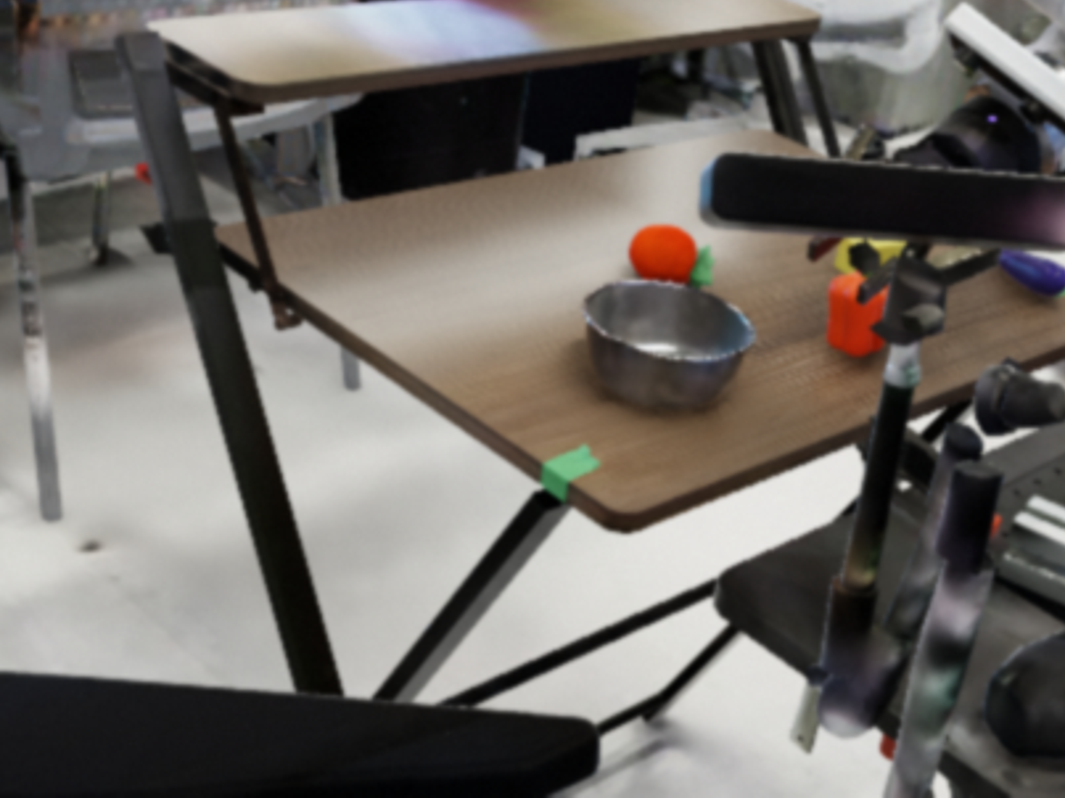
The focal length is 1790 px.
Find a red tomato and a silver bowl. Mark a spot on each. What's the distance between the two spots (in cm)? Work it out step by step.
Red tomato: at (651, 244), depth ≈ 135.2 cm
Silver bowl: at (669, 347), depth ≈ 126.6 cm
Gap across the image ≈ 7.9 cm
Depth gap = 135.2 - 126.6 = 8.6 cm
Distance = sqrt(gap across the image^2 + depth gap^2) = sqrt(7.9^2 + 8.6^2) = 11.7 cm
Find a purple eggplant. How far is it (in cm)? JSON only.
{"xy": [1026, 268], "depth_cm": 149.3}
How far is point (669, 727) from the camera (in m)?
2.015
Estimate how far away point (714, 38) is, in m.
1.567
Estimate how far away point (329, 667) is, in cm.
129.1
